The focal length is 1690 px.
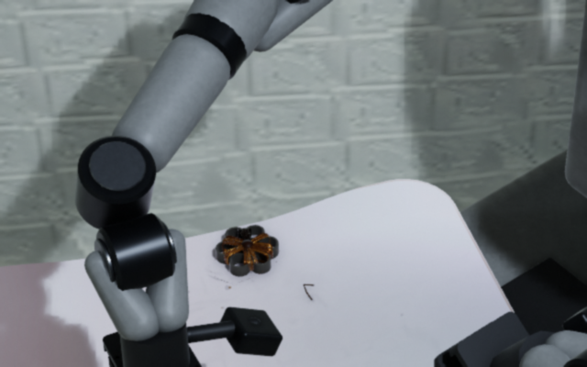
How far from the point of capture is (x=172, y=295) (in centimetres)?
139.8

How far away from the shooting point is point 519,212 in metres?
1.908

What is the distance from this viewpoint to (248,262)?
173.6cm

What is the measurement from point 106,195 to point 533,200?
0.697m

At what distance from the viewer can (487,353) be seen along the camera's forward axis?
129.8cm

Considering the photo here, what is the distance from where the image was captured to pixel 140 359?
1.404 metres

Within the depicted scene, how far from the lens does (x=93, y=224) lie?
1408 millimetres

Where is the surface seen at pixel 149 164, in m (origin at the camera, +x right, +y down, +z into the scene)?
(-0.118, -0.015, 1.387)

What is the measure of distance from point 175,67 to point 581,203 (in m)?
0.654

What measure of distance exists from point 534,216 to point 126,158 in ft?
2.173

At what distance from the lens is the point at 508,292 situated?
5.928 ft

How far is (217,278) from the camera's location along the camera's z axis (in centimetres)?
173.9

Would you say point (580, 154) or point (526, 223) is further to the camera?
point (526, 223)

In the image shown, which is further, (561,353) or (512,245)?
(512,245)

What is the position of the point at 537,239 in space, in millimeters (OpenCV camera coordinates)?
(271, 61, 1876)

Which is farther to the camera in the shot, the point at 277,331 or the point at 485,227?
the point at 485,227

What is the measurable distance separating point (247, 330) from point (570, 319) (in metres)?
0.281

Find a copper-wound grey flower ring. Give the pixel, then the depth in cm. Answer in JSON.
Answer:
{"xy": [263, 250], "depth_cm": 174.6}
